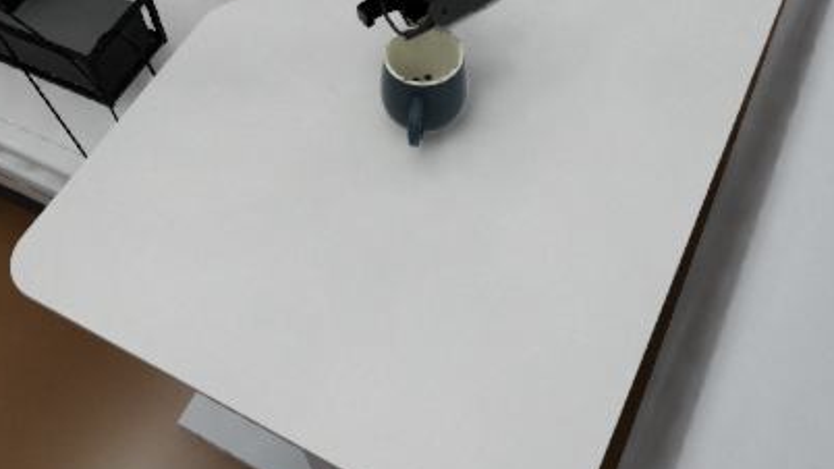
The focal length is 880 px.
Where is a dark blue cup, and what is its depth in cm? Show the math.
Location: (430, 102)
Endpoints: (380, 93), (468, 82)
Size in the image = √((468 − 380)² + (93 − 82)²) = 89 px
Actual size ≈ 9.1 cm
Distance from the camera = focal length × actual size / size in the image = 880 × 9.1 / 89 = 90.0 cm
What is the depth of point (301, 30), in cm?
103.6
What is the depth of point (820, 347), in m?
0.454
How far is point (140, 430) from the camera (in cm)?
155.3
